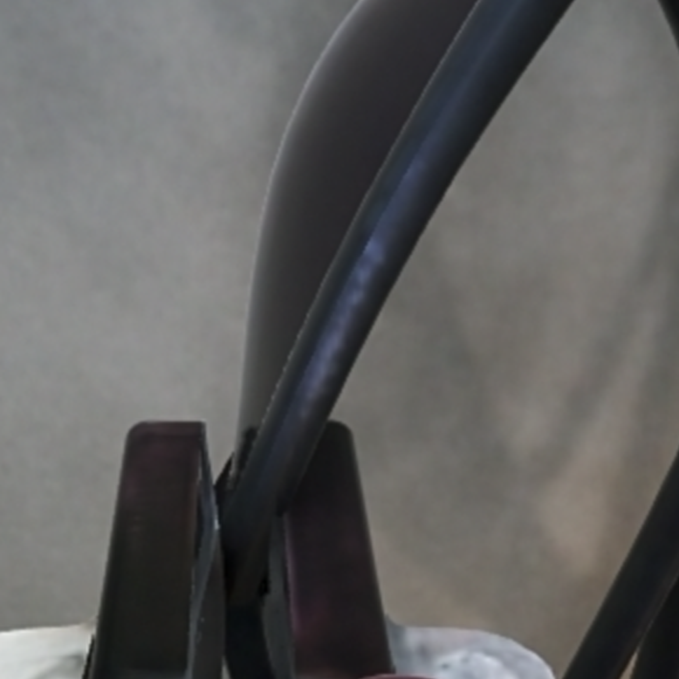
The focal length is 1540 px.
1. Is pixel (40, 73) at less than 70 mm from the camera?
no
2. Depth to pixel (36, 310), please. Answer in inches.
I'd estimate 7.3 in.
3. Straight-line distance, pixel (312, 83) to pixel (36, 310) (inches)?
approx 2.8 in
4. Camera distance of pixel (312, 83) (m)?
0.127 m.
